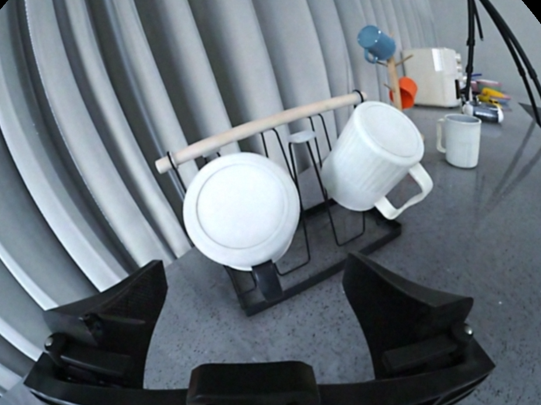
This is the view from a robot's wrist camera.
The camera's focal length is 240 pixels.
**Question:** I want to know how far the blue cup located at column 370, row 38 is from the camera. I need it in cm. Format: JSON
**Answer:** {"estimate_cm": 36.4}

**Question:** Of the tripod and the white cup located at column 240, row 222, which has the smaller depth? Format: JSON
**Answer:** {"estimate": "white cup"}

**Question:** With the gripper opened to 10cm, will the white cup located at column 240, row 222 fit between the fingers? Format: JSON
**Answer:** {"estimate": true}

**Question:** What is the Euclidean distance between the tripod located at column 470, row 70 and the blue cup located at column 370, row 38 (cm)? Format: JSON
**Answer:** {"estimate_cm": 75.4}

